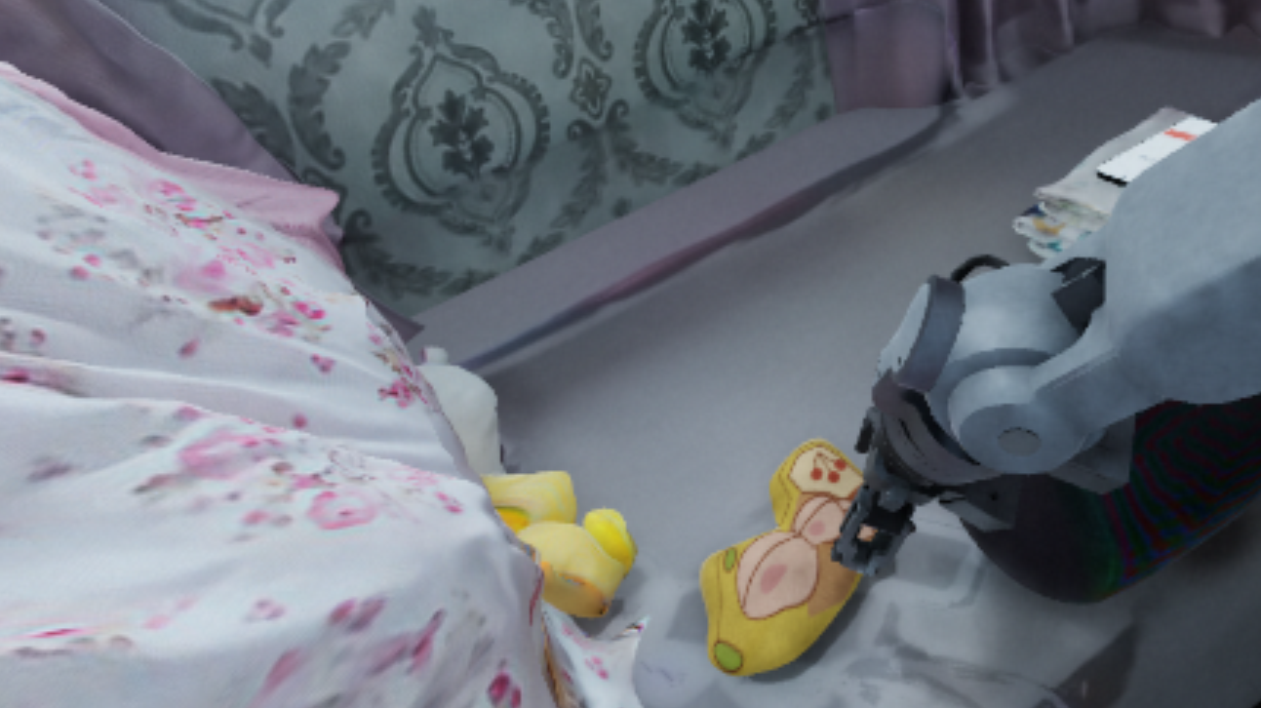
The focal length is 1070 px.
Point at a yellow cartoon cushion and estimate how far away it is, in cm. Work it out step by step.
Position in the image: (776, 577)
Edges: (752, 538), (841, 608)
Span in the image = √((841 - 752)² + (608 - 538)²) = 113 px
Real span ≈ 8.9 cm
Depth = focal length × real span / span in the image = 1070 × 8.9 / 113 = 84.3 cm
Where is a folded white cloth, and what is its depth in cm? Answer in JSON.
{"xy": [1104, 194], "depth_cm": 111.5}
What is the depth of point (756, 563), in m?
0.827
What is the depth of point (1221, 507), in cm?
74.7
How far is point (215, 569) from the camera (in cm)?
54.0
